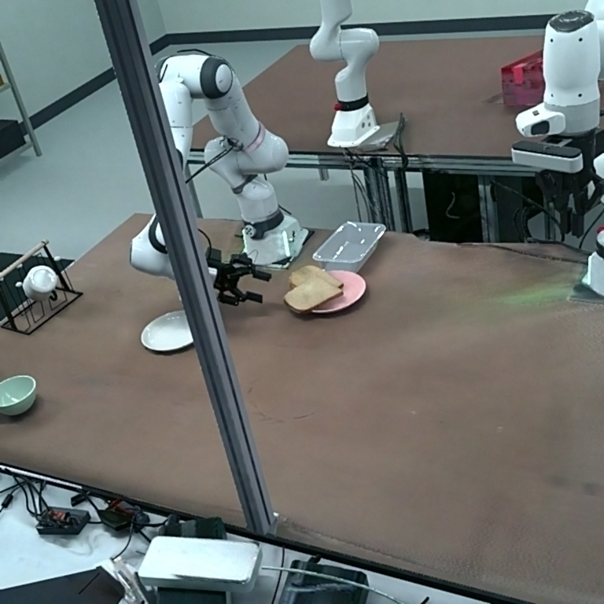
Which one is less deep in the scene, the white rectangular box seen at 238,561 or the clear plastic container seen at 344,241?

the white rectangular box

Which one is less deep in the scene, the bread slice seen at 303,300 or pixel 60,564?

pixel 60,564

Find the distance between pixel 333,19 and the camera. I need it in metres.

3.10 meters

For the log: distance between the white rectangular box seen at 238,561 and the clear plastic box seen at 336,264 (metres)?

1.07 meters

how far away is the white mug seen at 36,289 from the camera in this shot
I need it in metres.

2.51 meters

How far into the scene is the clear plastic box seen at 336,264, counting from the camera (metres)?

2.47 meters

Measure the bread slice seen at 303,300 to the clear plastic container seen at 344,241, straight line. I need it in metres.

0.28 meters

